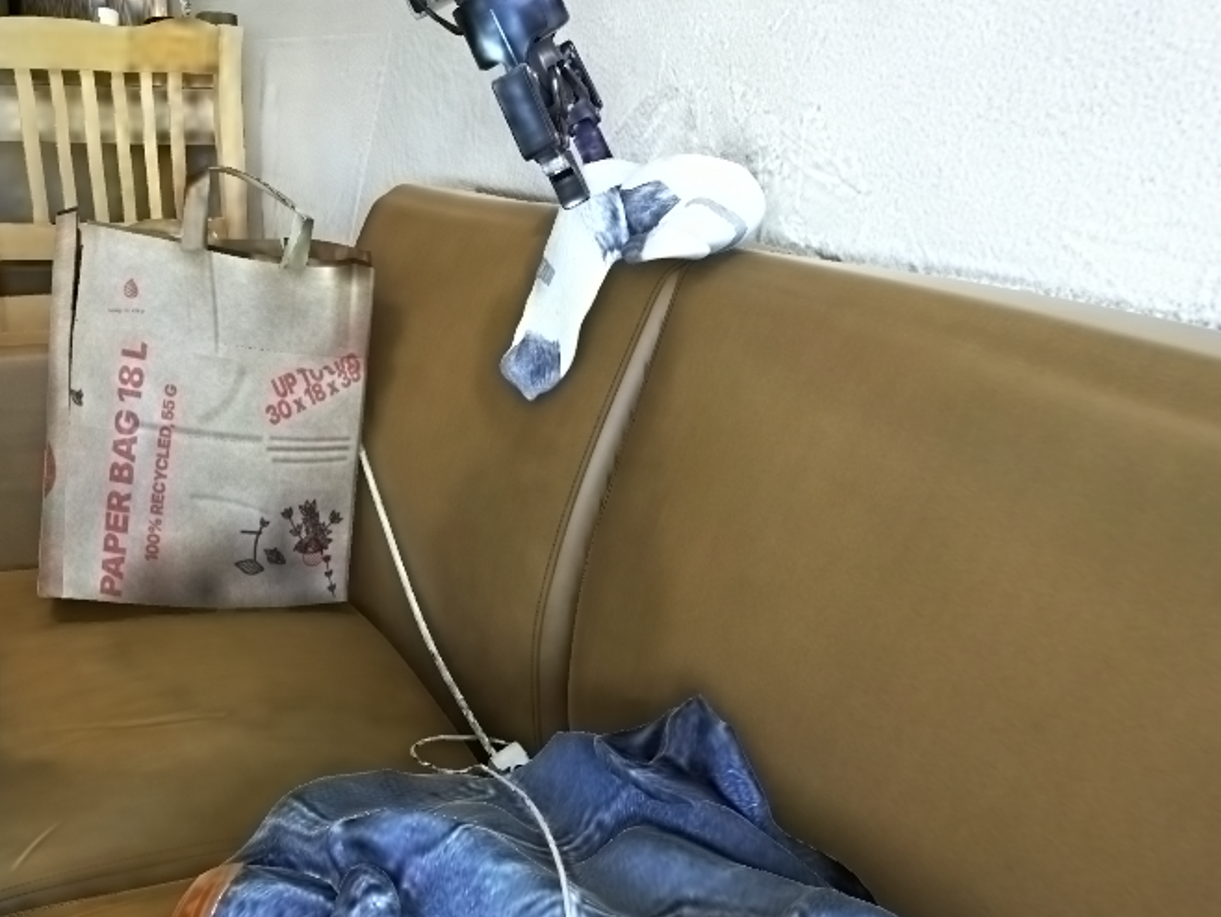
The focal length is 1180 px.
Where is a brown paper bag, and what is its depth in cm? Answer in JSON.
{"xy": [138, 485], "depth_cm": 110.5}
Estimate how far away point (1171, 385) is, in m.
0.56
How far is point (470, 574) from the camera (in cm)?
100.8
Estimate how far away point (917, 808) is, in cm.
60.2
